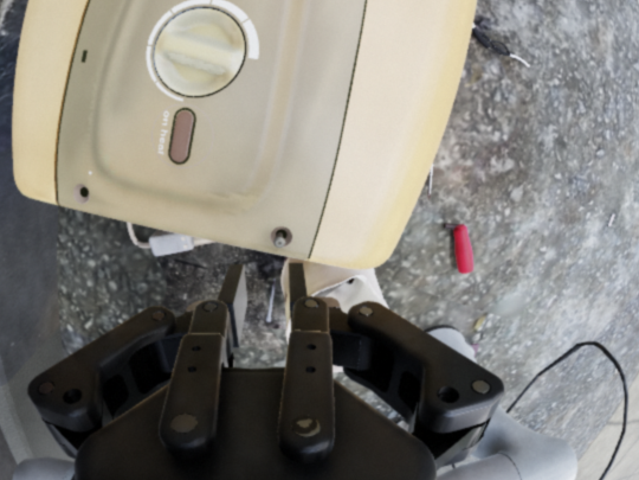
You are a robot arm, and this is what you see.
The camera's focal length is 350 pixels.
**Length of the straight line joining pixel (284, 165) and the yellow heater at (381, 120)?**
About 6.4 centimeters.

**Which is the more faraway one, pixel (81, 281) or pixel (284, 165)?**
Pixel (81, 281).

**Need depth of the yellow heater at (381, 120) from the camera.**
About 19.9 centimeters.

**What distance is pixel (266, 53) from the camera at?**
About 16.9 centimeters.

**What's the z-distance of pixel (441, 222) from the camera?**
About 60.5 centimeters.

